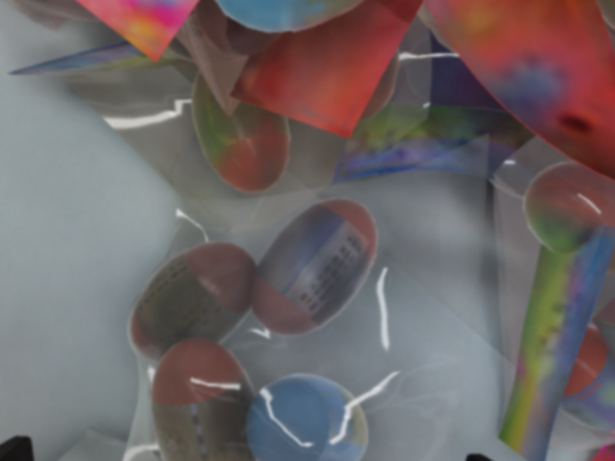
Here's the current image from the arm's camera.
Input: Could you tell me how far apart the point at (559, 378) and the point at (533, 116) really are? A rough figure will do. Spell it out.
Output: Eight centimetres.
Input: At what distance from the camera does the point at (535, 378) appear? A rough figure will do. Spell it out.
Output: Seventeen centimetres.
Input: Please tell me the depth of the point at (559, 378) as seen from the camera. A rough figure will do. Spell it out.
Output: Sixteen centimetres.
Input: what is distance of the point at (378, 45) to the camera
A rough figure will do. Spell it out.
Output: Thirteen centimetres.
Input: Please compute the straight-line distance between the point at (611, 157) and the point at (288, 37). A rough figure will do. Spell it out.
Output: Eight centimetres.
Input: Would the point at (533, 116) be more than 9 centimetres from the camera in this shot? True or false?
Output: True.
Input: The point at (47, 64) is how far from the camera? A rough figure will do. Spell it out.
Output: Sixteen centimetres.
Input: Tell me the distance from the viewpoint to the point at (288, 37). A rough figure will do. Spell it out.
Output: Thirteen centimetres.
